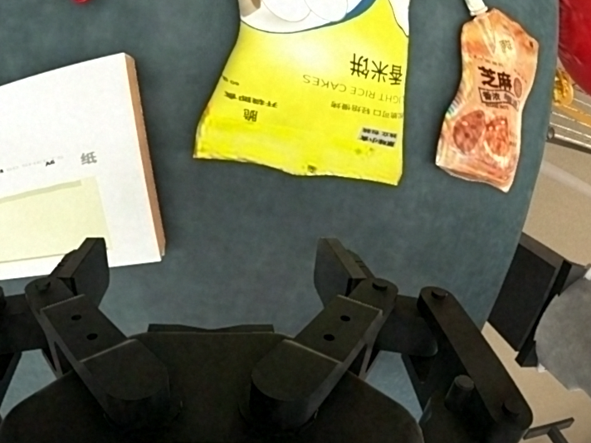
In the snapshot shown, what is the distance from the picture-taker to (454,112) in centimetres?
33.3

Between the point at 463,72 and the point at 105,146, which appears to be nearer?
the point at 105,146

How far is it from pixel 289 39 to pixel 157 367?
26.1 cm

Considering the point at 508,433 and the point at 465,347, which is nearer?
the point at 508,433

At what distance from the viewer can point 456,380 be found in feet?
0.242

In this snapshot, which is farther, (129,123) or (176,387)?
(129,123)

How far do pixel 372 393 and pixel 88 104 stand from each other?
278 millimetres

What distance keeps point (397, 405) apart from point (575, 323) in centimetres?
51.9

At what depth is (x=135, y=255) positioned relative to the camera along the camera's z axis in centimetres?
29.4

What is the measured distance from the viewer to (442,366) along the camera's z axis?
0.290 ft

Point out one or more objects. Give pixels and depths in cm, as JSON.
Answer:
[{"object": "white box", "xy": [41, 188], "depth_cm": 25.8}, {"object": "orange pink food pouch", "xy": [500, 73], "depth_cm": 32.4}]

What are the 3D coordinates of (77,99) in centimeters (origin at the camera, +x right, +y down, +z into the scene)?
(-16.2, -9.9, 24.5)

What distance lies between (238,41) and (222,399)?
273 mm

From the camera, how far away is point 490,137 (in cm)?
33.1

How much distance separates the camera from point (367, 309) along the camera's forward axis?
89 mm

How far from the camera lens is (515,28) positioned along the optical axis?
12.92 inches

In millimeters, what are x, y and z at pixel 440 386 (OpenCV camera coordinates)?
(40, 41, 87)

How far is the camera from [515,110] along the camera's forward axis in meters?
0.336
